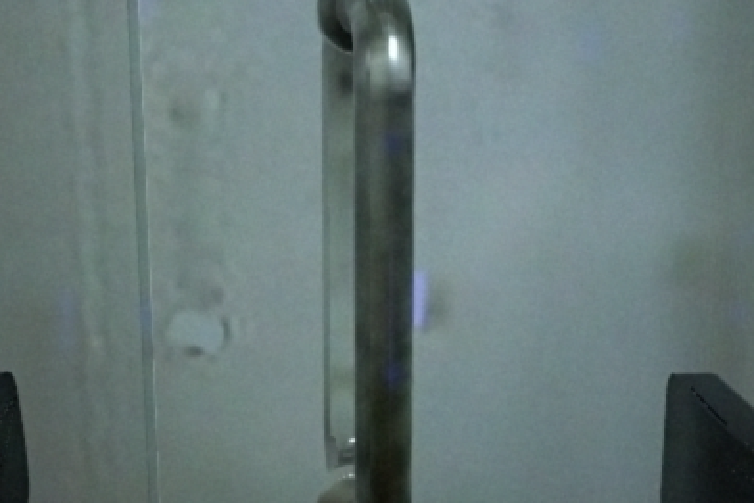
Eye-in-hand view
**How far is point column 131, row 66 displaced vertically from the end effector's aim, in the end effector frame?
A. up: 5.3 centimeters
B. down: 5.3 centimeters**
A.

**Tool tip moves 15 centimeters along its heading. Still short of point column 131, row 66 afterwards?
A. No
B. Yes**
B.

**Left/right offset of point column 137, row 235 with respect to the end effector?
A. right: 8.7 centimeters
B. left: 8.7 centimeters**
B.

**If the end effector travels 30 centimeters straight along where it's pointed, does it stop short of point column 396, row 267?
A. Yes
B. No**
B.

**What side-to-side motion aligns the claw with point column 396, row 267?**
right: 1.0 centimeters

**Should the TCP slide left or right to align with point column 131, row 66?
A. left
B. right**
A.

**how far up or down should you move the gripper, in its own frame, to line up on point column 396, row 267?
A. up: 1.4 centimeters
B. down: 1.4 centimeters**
B.

